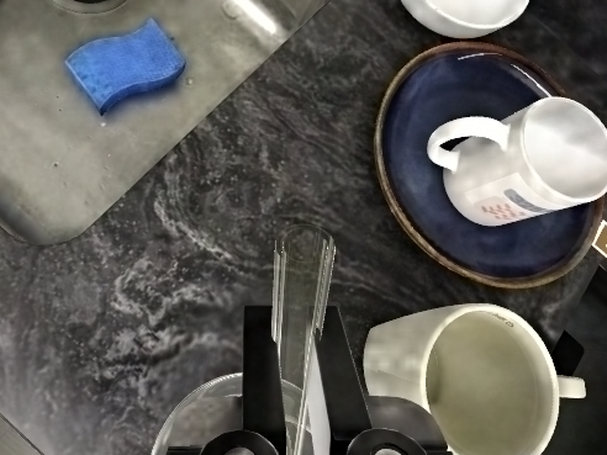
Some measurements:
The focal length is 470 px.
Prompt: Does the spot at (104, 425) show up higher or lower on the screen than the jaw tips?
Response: lower

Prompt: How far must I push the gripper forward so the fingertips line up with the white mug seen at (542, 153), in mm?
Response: approximately 298 mm

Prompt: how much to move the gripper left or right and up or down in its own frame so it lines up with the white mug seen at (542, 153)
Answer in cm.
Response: 23.8 cm to the right / 3.4 cm down

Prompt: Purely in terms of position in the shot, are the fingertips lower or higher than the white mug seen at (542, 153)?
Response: lower

